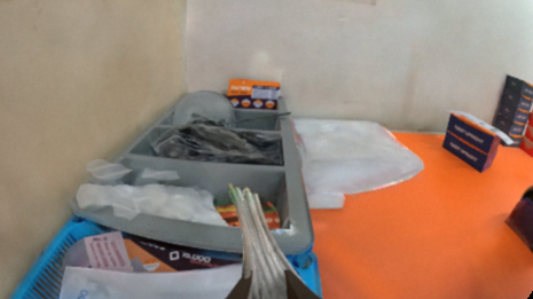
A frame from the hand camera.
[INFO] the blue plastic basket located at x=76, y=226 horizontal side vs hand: left
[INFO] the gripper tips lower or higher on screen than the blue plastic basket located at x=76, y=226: lower
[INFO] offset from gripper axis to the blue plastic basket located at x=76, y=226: left 0.24 meters, down 0.06 meters
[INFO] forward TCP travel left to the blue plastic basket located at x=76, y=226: 0.10 meters
